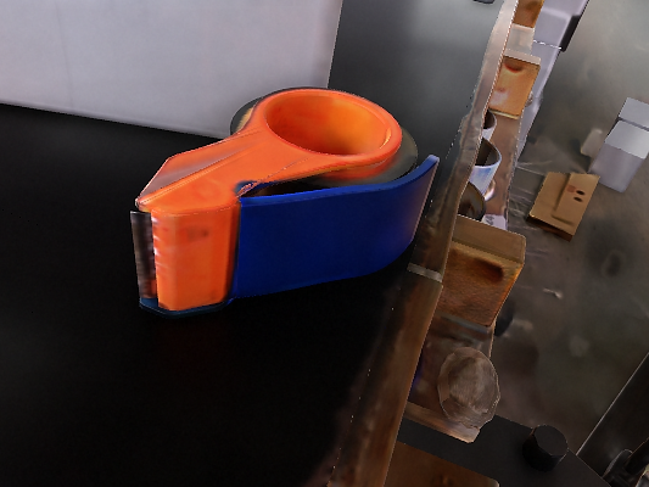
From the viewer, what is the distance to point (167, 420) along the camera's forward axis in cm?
21.2

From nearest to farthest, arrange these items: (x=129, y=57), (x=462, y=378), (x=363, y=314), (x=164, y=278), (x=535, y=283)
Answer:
(x=164, y=278), (x=363, y=314), (x=129, y=57), (x=462, y=378), (x=535, y=283)

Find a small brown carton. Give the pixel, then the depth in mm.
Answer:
[572, 197], 1928 mm

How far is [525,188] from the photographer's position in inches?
78.28

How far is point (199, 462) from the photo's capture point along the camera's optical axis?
0.201 metres

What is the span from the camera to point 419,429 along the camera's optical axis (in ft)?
2.699

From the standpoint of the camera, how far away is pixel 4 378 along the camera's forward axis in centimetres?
21.6

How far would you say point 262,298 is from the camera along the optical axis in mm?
268

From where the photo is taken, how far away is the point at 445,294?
433 mm

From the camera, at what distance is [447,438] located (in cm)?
81.7

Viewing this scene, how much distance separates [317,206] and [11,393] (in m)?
0.145

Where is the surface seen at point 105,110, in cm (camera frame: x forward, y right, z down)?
(36.1, -14.7, -9.0)

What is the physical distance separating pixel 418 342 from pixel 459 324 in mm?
200

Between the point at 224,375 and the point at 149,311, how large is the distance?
5.0cm

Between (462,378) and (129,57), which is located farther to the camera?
(462,378)

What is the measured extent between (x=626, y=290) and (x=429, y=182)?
5.256 feet

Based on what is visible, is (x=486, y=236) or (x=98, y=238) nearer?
(x=98, y=238)

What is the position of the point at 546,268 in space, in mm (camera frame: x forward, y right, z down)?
(1641, 689, 78)
